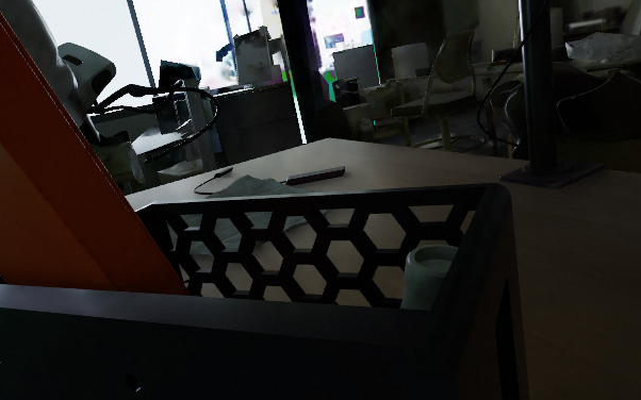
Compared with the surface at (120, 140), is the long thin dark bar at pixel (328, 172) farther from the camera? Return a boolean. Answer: true
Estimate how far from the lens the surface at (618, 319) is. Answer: Roughly 28.9 centimetres from the viewpoint.
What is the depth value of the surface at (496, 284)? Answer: The surface at (496, 284) sits about 10.6 centimetres away.
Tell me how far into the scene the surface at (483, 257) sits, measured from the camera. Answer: 9.8 centimetres, roughly.
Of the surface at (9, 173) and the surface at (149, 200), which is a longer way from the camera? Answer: The surface at (149, 200) sits farther back.
